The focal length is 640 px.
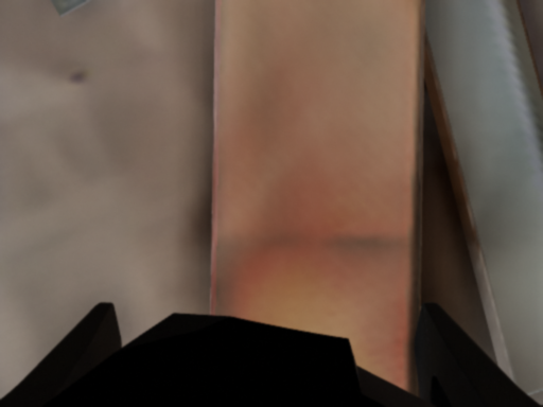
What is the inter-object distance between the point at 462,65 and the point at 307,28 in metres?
0.041

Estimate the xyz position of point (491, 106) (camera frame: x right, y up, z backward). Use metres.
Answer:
(0.052, 0.023, -0.150)

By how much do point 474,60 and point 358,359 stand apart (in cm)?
7.4

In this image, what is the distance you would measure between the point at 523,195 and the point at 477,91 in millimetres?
27

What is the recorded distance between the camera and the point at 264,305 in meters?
0.136

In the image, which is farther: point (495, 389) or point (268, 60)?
point (268, 60)

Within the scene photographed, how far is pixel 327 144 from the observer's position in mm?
135

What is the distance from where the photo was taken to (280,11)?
0.434 feet

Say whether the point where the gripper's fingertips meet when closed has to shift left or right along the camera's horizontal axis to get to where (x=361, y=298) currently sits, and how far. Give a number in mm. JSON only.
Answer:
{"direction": "right", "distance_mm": 20}

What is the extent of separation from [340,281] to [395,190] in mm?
23

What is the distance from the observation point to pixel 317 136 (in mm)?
135

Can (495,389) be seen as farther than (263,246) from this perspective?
No

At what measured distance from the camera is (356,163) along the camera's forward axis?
136 mm

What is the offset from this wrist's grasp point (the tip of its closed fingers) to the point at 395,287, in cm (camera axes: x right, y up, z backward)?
(2.8, 0.7, -0.2)

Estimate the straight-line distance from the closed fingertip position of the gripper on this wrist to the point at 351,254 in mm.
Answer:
23

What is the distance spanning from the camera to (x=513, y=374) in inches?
5.95

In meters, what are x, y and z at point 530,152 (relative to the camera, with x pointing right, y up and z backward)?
(0.062, 0.012, -0.151)

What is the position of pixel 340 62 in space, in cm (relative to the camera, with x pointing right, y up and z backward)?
(1.5, 3.0, -13.4)

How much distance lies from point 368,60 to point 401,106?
0.012m

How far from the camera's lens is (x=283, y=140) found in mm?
134

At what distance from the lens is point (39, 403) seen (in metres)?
0.097

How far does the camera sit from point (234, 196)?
0.134 m

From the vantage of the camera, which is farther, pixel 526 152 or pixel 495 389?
pixel 526 152
